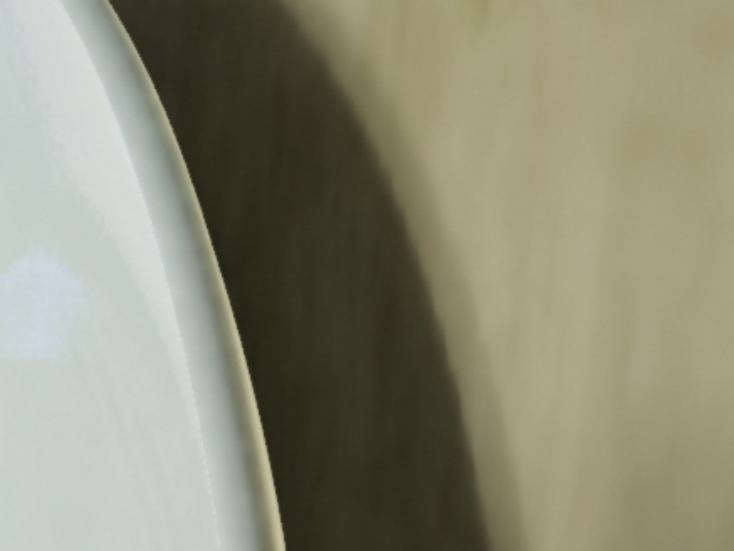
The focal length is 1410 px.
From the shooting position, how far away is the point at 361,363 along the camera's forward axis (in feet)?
0.39

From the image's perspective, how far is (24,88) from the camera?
154 millimetres

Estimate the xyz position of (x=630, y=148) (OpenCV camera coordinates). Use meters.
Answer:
(0.017, -0.008, 0.094)

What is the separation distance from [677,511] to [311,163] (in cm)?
5.1

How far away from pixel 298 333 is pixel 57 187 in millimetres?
44

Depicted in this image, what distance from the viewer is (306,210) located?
0.13m

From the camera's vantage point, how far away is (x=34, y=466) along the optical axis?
0.16m

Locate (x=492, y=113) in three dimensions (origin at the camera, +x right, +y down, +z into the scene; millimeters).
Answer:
(9, -12, 106)

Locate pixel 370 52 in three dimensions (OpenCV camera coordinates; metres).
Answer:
(0.000, -0.018, 0.119)

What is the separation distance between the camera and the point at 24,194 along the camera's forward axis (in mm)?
168

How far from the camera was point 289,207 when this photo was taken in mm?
129

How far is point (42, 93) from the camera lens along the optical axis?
0.491ft

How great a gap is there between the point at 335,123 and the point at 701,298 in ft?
0.14

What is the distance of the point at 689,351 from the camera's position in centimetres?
8.9

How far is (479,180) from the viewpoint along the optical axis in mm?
107
